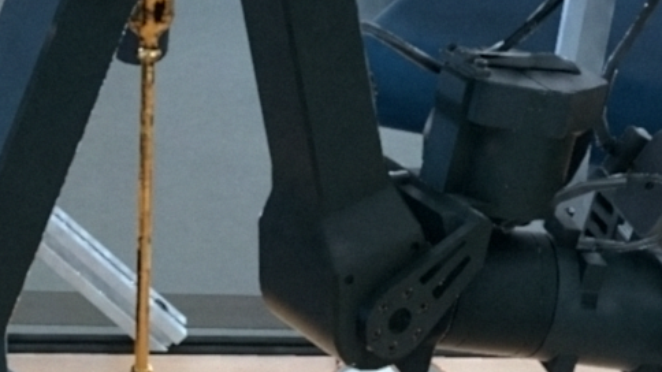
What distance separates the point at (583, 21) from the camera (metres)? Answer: 3.0 meters.
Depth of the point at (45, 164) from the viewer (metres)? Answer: 1.6 meters.
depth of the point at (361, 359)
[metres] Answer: 1.7 meters.
